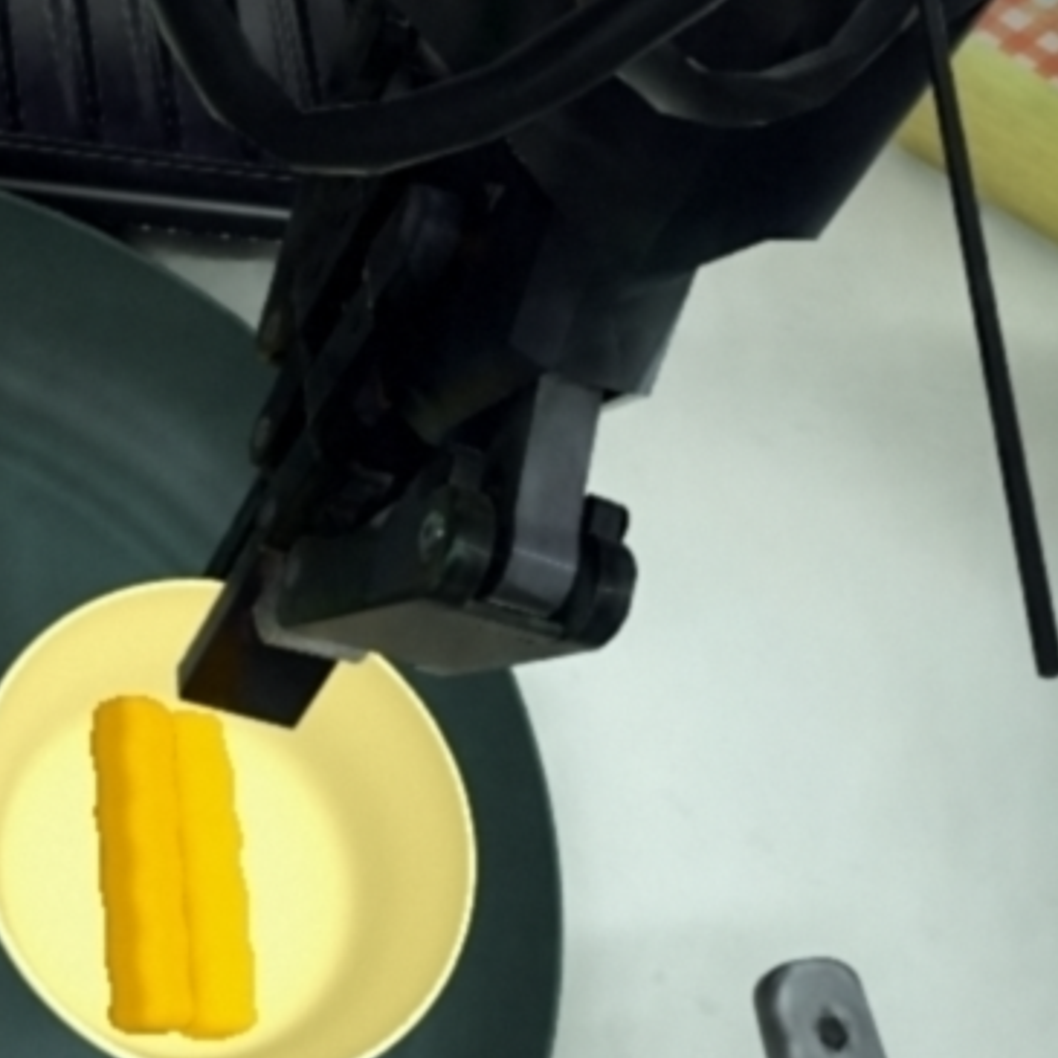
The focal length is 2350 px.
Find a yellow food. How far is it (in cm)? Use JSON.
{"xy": [131, 926], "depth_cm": 36.8}
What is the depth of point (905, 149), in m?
0.605
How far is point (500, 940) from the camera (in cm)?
44.6
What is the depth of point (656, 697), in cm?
51.5
